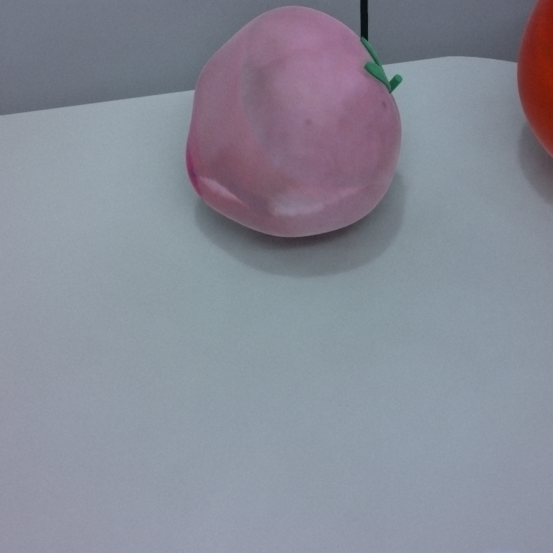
Operator: Please estimate how far the spot at pixel (116, 436) lies from the pink fruit at (334, 117). Give it in centimetres.
Robot: 10.4 cm
Operator: How much farther off is the spot at pixel (16, 129) than the spot at pixel (116, 436) in centimetres?
Robot: 10.1 cm
Operator: Distance of the spot at pixel (134, 476) relative to the spot at pixel (204, 410) in centimetres?
Robot: 2.8 cm
Operator: Estimate the distance that separates the spot at pixel (329, 54) and the spot at pixel (16, 129). Give it in centimetres.
Robot: 12.8 cm
Operator: Kindly provide the distance between the spot at pixel (201, 441) and the spot at pixel (256, 479). Give it in centimetres.
Robot: 2.0 cm
Operator: From the camera, how far is the spot at pixel (256, 479) in centimetres?
Robot: 43.5 cm
Operator: More than 90 cm between the camera and the pink fruit at (334, 117)?
Robot: no
